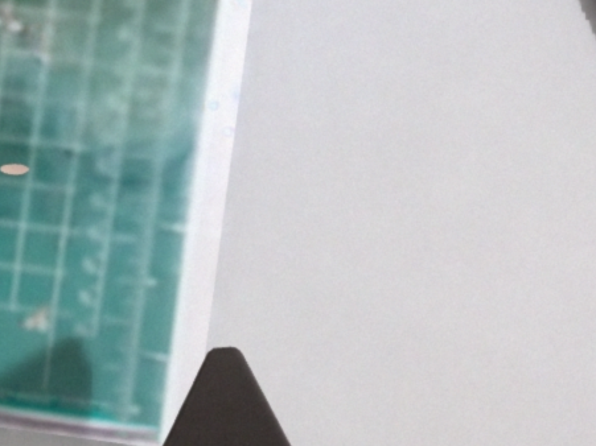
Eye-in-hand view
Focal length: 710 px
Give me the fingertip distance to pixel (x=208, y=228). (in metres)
roughly 0.101 metres
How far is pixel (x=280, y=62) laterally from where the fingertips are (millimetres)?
19 millimetres right
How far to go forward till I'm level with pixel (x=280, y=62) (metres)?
roughly 0.120 metres
